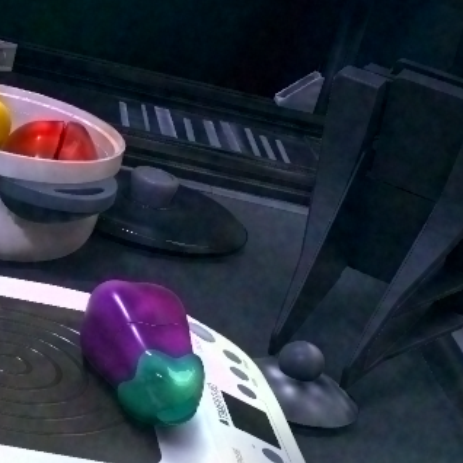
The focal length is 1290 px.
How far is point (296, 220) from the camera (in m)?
0.790
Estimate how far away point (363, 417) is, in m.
0.561
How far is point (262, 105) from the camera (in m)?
0.969
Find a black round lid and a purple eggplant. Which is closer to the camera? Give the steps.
Black round lid: at (216, 233), depth ≈ 69.8 cm
Purple eggplant: at (131, 358), depth ≈ 43.1 cm
Depths: 43.1 < 69.8
Answer: purple eggplant
